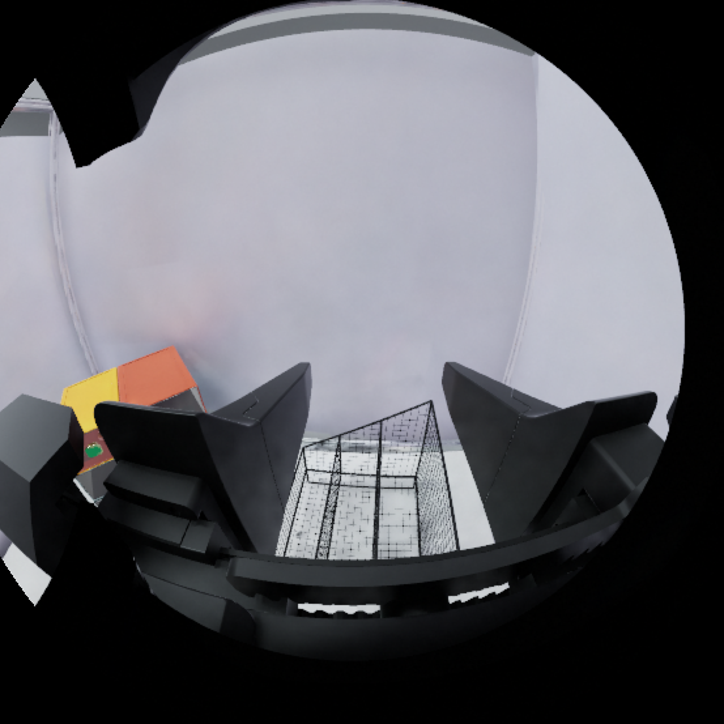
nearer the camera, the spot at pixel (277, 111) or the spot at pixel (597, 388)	the spot at pixel (597, 388)
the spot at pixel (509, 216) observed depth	472 mm
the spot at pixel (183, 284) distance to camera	559 mm
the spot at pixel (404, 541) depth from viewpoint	462 mm
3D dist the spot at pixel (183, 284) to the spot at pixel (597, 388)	818 mm
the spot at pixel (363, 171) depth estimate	446 mm
